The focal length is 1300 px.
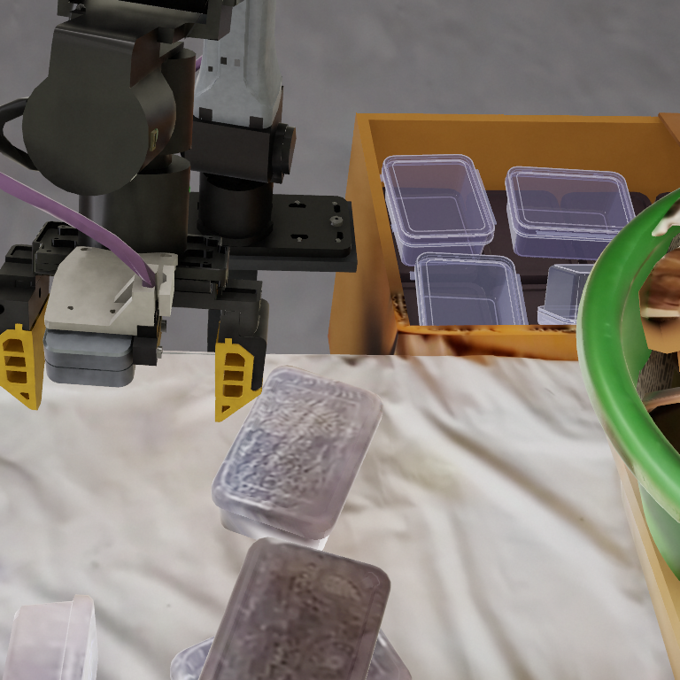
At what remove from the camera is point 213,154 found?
39.71 inches

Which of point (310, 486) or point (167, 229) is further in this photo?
point (310, 486)

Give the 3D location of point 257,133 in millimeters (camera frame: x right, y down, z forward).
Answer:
(-63, -157, 987)

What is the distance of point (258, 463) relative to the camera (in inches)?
36.16

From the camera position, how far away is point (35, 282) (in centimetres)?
68.7

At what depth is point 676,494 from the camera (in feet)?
2.279

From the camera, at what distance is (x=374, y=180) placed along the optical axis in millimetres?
1187

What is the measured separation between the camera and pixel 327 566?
81.1cm

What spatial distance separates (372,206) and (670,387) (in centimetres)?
35.6

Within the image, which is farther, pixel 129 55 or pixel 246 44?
pixel 246 44

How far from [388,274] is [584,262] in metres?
0.251

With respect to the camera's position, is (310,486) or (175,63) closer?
(175,63)

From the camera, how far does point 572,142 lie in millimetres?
1296

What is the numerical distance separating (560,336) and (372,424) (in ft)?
0.687

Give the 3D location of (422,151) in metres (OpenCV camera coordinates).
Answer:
(0.082, -0.186, 1.285)

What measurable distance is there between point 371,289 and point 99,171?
622 millimetres

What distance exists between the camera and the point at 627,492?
90.4 cm

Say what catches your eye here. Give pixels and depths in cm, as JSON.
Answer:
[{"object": "packed box", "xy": [322, 438], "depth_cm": 93.9}, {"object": "empty box", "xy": [547, 199], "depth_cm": 124.3}]
